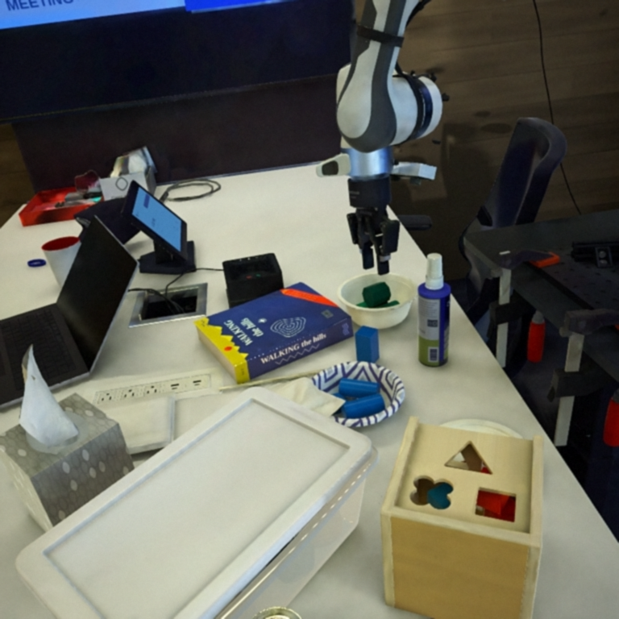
The distance between the camera and the white lidded clear plastic bin at pixel (331, 527) comes out to 617 mm.
The blue book at pixel (276, 327) and the white lidded clear plastic bin at pixel (331, 527) sit about 469 mm from each other.
The depth gap between the wooden shape sorter box at pixel (454, 567) and the farther pixel (353, 342) is 513 mm.
Of pixel (135, 172) and the blue book at pixel (276, 327), the one nearer the lens is the blue book at pixel (276, 327).
Of the two, the tablet at pixel (146, 208) and pixel (128, 574), the one nearest the camera is pixel (128, 574).
Of pixel (590, 219) and pixel (309, 494), the one farther from the camera is pixel (590, 219).
The photo places pixel (198, 543) at a depth of 543 mm.
